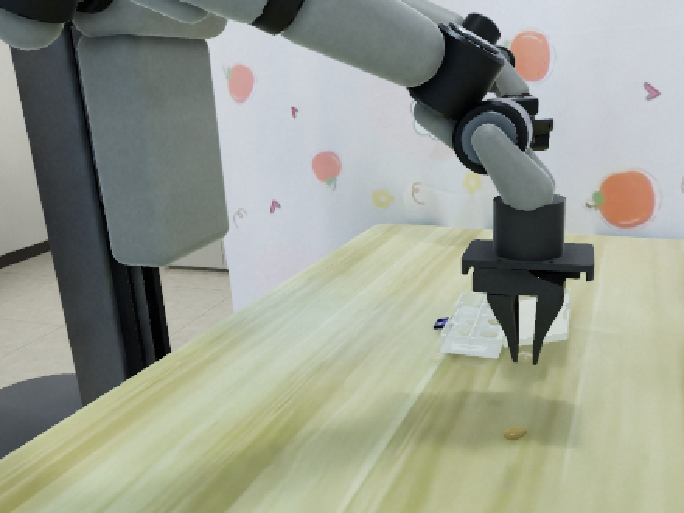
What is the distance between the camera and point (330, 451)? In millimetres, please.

494 millimetres

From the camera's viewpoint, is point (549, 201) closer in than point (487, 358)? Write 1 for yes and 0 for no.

1

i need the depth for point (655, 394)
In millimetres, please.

553 millimetres

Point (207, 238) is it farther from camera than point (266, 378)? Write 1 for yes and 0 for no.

1

